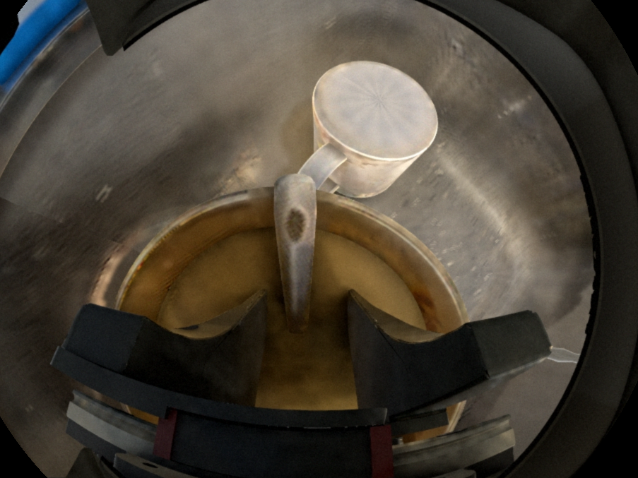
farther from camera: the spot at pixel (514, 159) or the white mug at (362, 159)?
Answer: The spot at pixel (514, 159).
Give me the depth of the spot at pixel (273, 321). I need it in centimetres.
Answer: 13.5 cm.
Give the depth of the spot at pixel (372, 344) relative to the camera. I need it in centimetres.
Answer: 8.8 cm.
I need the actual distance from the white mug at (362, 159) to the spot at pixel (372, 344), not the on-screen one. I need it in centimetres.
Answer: 9.7 cm.
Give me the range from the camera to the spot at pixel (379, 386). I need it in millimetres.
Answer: 77 mm.
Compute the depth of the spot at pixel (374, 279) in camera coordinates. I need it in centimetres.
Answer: 14.2 cm.
